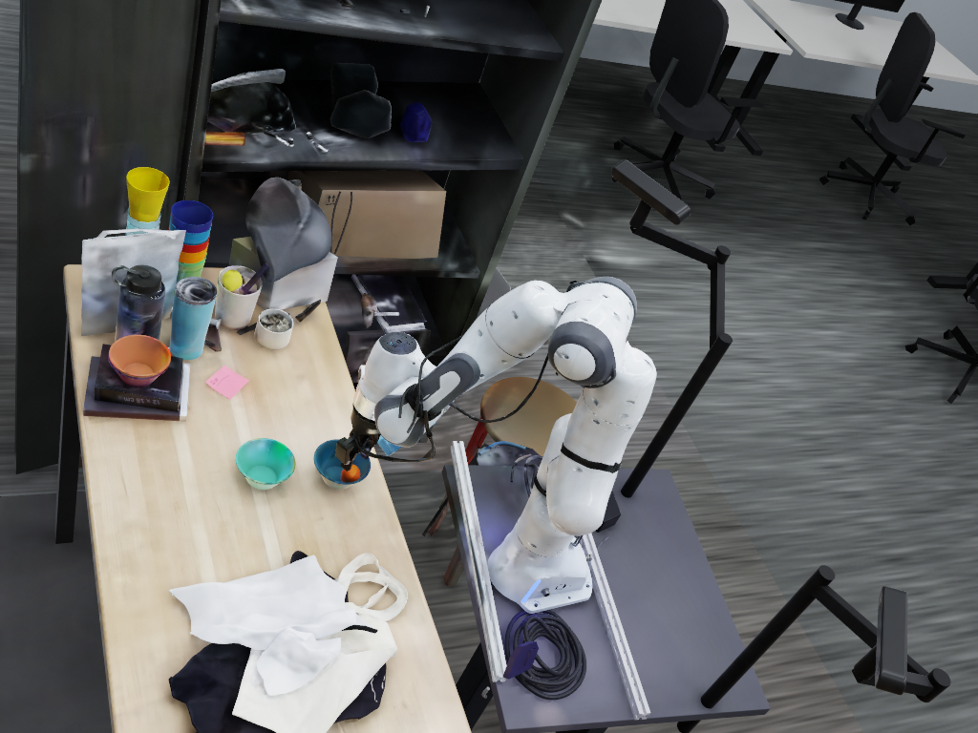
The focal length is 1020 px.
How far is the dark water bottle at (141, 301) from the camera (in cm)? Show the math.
Physical size ~ 9.2 cm
Opposite edges: (118, 303), (164, 301)
Apparent size = sqrt((164 - 118)**2 + (303 - 301)**2) = 46 px
Depth = focal length * physical size / apparent size = 1020 * 9.2 / 46 = 204.0 cm
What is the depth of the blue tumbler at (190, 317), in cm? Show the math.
Physical size ~ 8.1 cm
Opposite edges: (172, 313), (210, 322)
Apparent size = sqrt((210 - 172)**2 + (322 - 313)**2) = 39 px
Depth = focal length * physical size / apparent size = 1020 * 8.1 / 39 = 211.8 cm
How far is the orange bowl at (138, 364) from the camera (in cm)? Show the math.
Physical size ~ 12.0 cm
Opposite edges: (108, 356), (170, 356)
Apparent size = 170 - 108 = 62 px
Depth = focal length * physical size / apparent size = 1020 * 12.0 / 62 = 197.4 cm
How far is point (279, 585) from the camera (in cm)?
186.6
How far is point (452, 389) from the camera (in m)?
1.735
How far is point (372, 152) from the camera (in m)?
2.826
